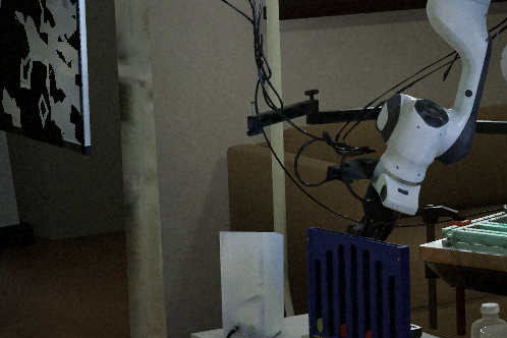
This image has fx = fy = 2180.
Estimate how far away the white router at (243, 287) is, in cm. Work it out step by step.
Physical size ≈ 12.5 cm
Edges: (221, 287), (284, 287)
Size in pixels = 284 - 221 = 63 px
Depth = focal length × physical size / size in pixels = 2180 × 12.5 / 63 = 432.5 cm
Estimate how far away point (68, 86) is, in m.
4.52
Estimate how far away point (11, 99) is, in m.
4.79
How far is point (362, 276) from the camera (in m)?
3.81
